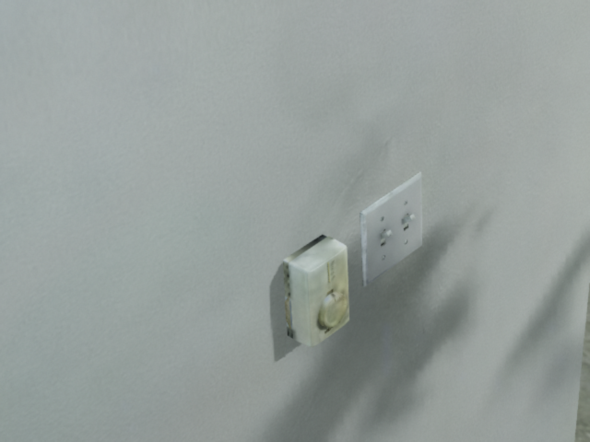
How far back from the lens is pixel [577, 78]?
Approximately 1.98 m.

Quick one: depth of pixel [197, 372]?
Approximately 1.56 m.

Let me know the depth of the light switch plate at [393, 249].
Approximately 1.76 m.

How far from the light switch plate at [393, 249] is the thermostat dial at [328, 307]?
Approximately 0.18 m.

